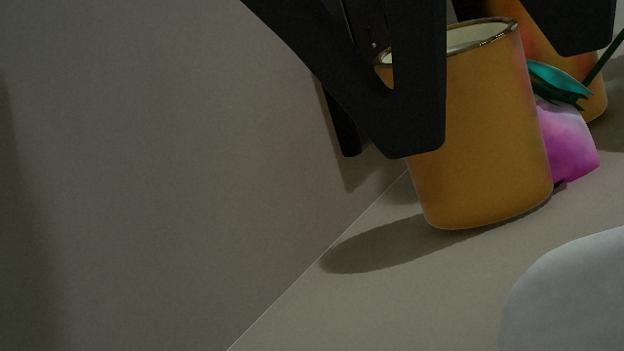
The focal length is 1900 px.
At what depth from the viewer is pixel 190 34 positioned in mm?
620

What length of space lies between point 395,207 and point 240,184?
9.7 centimetres

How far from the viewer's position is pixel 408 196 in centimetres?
72.3

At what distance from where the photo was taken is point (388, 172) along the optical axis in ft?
2.447

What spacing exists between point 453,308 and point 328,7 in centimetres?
16.1

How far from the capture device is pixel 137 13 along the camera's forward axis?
592 millimetres

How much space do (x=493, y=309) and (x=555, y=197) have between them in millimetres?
104

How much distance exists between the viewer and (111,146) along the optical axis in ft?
1.856

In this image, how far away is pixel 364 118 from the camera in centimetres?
41.6

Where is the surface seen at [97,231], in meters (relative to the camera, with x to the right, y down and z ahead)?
(-0.062, 0.016, 0.551)

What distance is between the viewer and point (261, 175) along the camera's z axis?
2.130 feet

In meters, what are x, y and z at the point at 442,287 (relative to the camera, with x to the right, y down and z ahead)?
(0.042, 0.036, 0.606)

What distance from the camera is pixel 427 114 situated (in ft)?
1.338

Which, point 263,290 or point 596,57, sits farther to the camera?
point 596,57

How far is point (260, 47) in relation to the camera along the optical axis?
664 millimetres

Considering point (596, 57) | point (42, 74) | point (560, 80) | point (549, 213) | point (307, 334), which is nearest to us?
point (42, 74)

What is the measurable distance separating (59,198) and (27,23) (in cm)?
5.0

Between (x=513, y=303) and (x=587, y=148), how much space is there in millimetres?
265

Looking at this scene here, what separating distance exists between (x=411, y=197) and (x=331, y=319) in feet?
0.403

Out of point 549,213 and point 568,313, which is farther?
point 549,213

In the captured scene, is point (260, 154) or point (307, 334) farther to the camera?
point (260, 154)

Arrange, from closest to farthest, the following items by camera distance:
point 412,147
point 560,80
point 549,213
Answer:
1. point 412,147
2. point 549,213
3. point 560,80

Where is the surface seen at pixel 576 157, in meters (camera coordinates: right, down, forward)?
(0.095, -0.006, 0.682)
